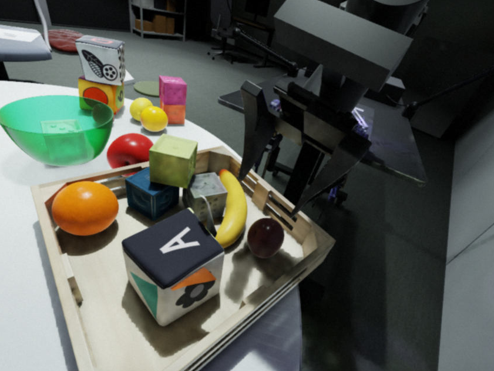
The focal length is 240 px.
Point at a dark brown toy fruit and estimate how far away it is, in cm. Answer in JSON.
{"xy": [262, 236], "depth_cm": 31.9}
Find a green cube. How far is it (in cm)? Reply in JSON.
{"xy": [166, 151], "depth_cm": 32.6}
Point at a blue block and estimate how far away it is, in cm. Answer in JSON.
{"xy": [158, 198], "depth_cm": 34.8}
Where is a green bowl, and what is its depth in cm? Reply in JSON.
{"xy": [64, 107], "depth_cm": 45.4}
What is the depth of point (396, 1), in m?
0.162
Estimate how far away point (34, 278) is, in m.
0.266
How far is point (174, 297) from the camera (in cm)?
22.7
